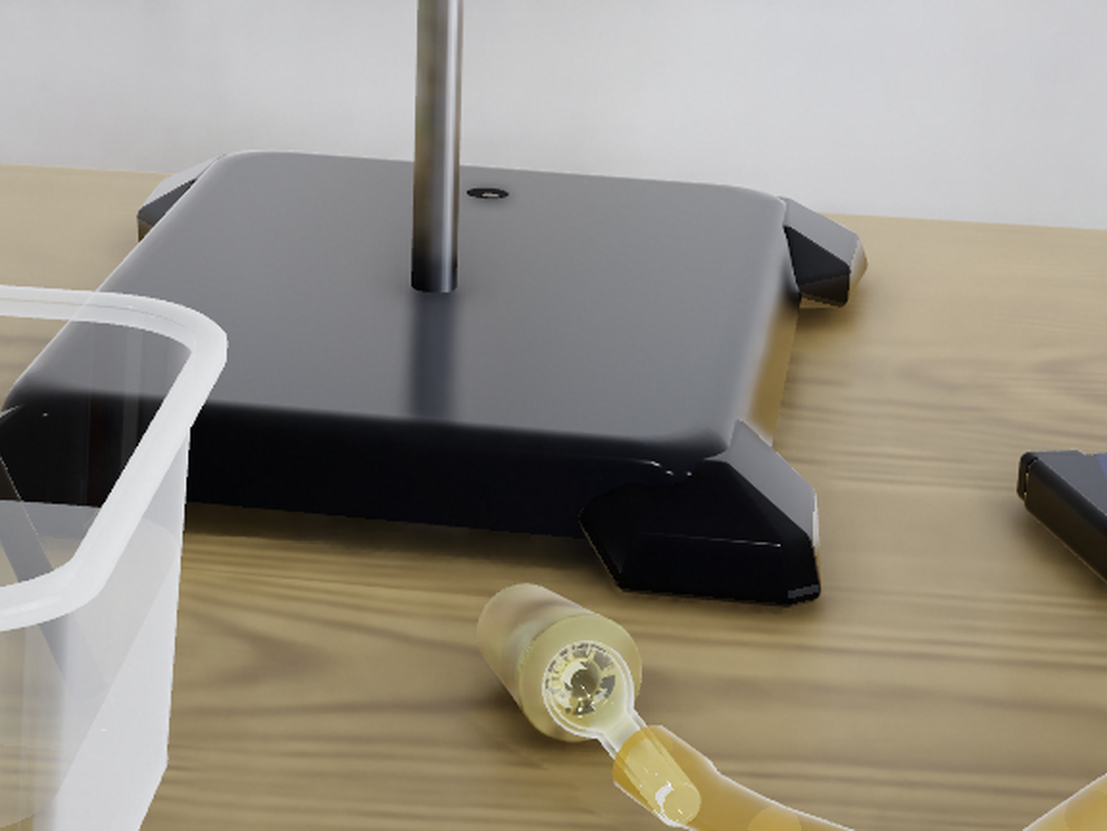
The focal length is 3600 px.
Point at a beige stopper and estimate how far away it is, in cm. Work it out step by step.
Pixel: (569, 695)
Edges: (536, 727), (592, 612)
Apparent size = sqrt((592 - 536)**2 + (727 - 612)**2) = 128 px
True size ~ 1.9 cm
Distance from the camera = focal length * true size / apparent size = 3600 * 1.9 / 128 = 53.4 cm
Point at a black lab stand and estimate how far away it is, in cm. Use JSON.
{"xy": [596, 356], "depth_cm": 65.5}
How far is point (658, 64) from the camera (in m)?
0.858
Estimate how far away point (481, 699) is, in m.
0.556
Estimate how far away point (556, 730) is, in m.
0.537
